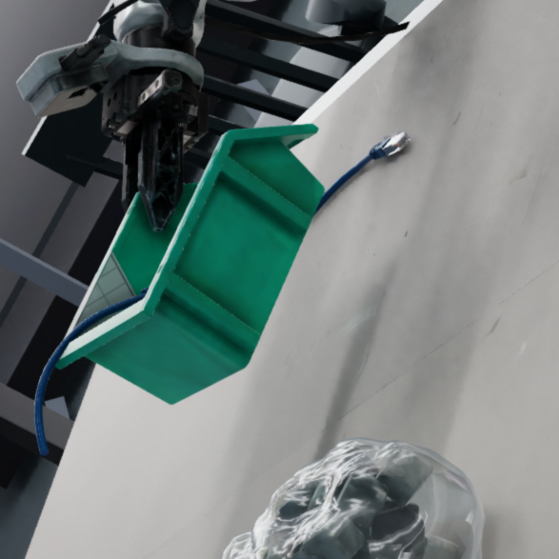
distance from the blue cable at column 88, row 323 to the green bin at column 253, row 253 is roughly 12 centimeters
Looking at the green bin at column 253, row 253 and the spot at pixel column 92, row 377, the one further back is the spot at pixel column 92, row 377.
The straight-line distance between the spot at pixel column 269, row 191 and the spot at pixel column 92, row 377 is 63 centimeters.
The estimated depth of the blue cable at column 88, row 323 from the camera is 144 centimeters.
